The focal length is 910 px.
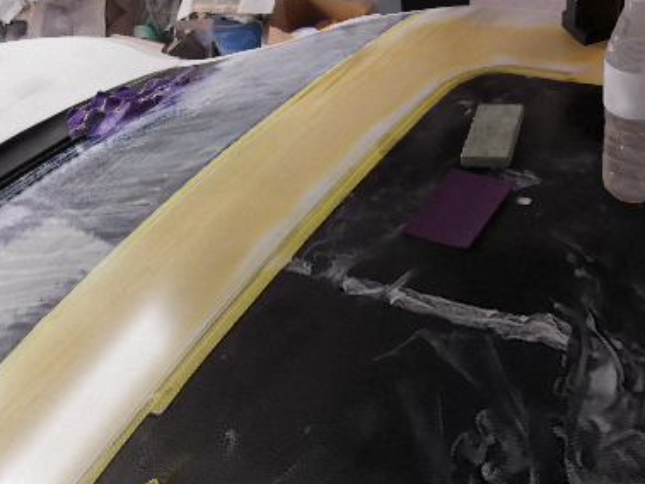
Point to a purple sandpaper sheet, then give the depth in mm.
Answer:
(480,196), 909 mm

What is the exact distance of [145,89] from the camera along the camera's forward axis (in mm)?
1840

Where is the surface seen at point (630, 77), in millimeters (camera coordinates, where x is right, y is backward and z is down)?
(266, -763, -142)

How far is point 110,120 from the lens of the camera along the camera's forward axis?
168.2 centimetres

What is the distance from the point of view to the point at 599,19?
109.6 cm

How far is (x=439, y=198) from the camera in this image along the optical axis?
0.921m

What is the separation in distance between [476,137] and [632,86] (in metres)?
0.227

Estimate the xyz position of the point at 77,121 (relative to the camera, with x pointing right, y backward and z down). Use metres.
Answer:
(-0.489, -1.855, -0.242)

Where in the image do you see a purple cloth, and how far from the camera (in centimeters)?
[104,120], 173.6 centimeters

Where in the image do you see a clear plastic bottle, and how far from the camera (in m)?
(627,113), 0.788 m

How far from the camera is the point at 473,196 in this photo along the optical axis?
2.993ft

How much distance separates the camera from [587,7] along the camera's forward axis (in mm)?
1089

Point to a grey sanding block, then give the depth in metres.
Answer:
(495, 126), 0.977 metres

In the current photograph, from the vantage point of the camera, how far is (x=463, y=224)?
88.4cm

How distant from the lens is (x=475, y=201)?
90.5cm
